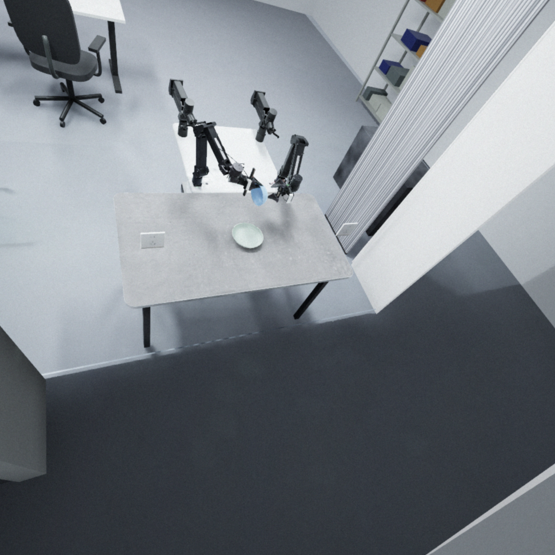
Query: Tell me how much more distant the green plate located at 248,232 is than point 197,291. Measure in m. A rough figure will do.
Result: ~0.3 m
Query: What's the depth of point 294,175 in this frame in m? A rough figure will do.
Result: ~2.0 m
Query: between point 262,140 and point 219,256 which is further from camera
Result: point 262,140
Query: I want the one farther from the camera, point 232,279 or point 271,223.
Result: point 271,223
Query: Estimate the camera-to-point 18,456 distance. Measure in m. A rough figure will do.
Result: ~1.3 m
